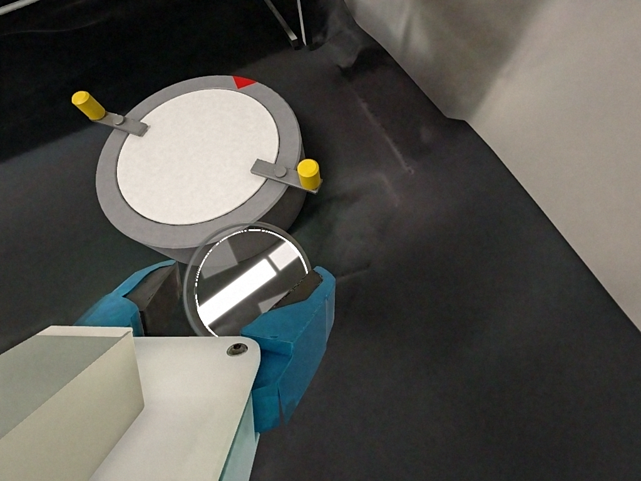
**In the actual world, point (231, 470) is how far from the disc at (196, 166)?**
26.2 cm.

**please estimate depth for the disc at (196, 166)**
26.8 cm.

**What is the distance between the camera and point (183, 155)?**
27.4 cm.

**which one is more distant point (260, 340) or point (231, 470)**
Point (260, 340).

